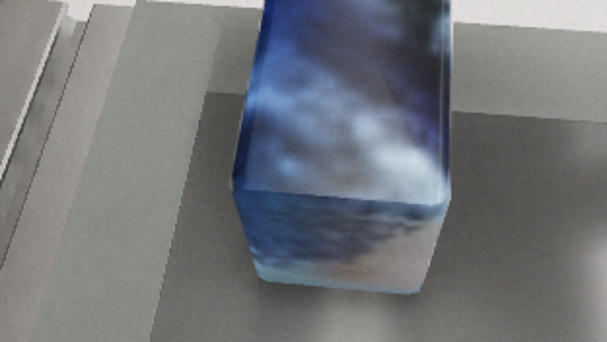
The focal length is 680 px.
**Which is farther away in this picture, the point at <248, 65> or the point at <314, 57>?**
I'd go with the point at <248, 65>.

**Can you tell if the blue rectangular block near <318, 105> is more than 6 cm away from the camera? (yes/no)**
yes

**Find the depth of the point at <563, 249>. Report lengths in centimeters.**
Its depth is about 16.7 cm.

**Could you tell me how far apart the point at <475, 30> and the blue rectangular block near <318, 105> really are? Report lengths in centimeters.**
Roughly 9.1 cm in a straight line.

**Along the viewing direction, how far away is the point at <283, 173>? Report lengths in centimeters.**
About 12.1 cm from the camera.

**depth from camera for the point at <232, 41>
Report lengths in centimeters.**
About 20.1 cm.

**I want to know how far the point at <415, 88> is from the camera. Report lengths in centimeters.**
12.8 cm, roughly.

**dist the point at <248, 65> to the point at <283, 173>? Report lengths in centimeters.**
Roughly 8.3 cm.

